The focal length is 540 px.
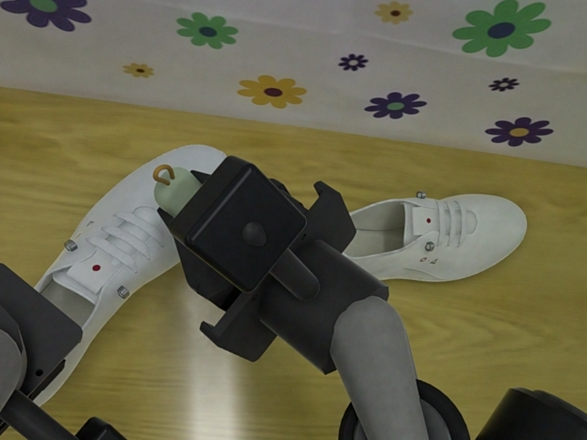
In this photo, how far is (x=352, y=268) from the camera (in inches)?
11.00

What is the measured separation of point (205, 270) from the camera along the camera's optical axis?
0.927 ft

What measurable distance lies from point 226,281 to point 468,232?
34.4 cm

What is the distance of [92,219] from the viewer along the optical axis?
42.1cm

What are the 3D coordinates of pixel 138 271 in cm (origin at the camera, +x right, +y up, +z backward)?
(-11.1, -3.7, -38.4)

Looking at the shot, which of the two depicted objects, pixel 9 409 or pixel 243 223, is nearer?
pixel 243 223

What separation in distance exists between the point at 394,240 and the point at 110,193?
294 millimetres

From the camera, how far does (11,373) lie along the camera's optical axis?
22.6 centimetres

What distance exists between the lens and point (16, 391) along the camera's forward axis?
0.261 meters

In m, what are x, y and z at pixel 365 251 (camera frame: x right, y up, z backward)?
(0.076, -0.033, -0.565)

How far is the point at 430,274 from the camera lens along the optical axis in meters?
0.564

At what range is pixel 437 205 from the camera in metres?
0.527

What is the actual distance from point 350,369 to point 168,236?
211 mm

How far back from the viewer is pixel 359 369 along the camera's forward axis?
0.791 feet

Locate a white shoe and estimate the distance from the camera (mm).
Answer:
[488,220], 560 mm

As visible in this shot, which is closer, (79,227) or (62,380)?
(62,380)

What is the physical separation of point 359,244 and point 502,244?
0.154 m

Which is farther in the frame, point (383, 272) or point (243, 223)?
point (383, 272)
